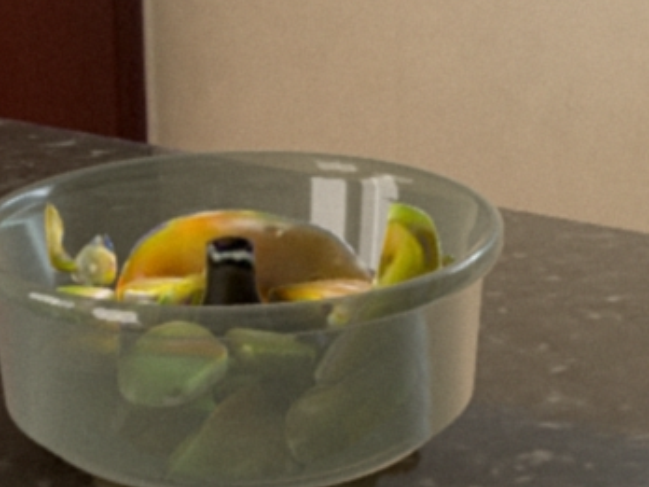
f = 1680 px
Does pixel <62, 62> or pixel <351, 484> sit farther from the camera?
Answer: pixel <62, 62>
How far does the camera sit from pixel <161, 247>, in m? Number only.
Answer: 0.472
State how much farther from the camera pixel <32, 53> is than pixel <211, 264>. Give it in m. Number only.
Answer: 1.825
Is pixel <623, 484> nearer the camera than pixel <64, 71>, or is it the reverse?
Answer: pixel <623, 484>
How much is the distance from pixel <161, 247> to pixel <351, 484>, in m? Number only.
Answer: 0.100
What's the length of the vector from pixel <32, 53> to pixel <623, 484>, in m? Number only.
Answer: 1.927
